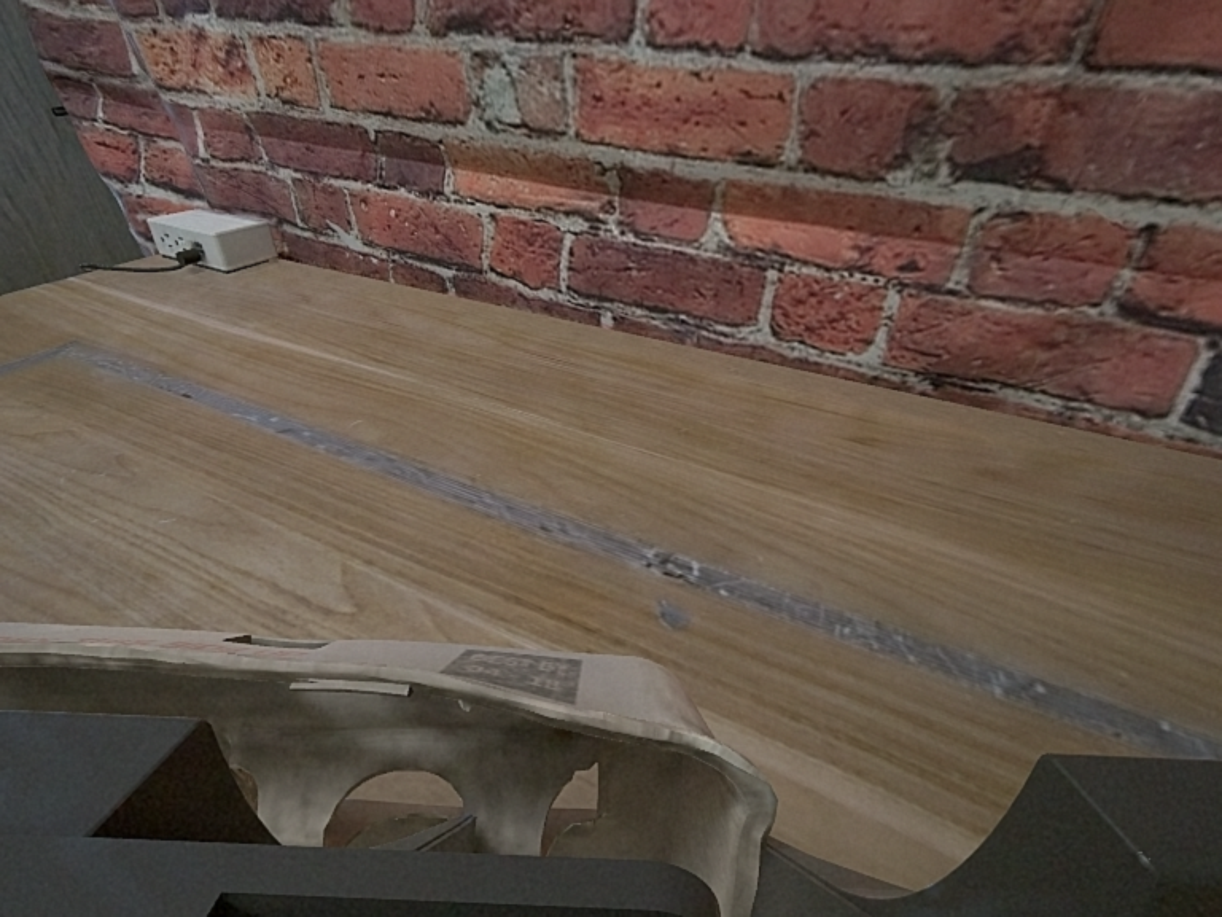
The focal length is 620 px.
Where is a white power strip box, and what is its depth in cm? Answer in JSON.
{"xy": [225, 234], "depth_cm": 71.5}
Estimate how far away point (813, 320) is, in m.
0.509
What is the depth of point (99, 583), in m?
0.324
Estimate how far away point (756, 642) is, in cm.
29.2
